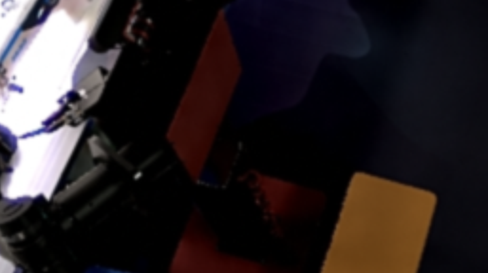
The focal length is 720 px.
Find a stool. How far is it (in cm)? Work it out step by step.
Pixel: (380, 230)
Edge pixels: (334, 232), (421, 259)
Apparent span = sqrt((421 - 334)^2 + (259 - 232)^2) = 91 px
Physical span: about 28.1 cm
Depth = focal length * physical span / apparent span = 720 * 28.1 / 91 = 222.3 cm
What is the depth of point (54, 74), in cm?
212.7
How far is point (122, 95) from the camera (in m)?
1.47
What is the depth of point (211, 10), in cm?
153.4
